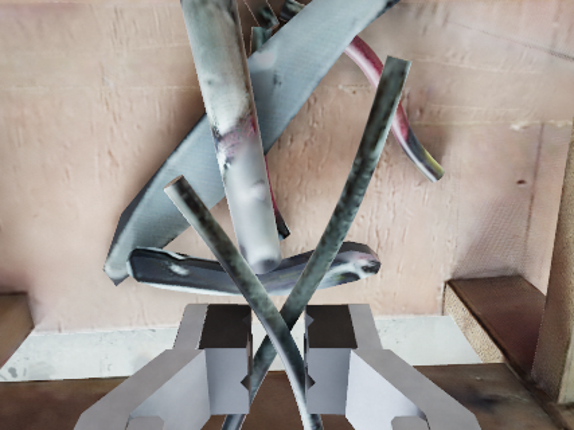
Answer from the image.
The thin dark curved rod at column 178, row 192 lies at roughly 9 cm from the camera.
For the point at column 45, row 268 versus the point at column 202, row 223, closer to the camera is the point at column 202, row 223.
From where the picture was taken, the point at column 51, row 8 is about 22 cm away.
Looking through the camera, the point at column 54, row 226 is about 25 cm away.
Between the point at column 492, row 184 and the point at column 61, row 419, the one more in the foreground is the point at column 61, row 419.
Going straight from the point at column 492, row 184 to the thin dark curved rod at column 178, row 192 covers 22 cm.
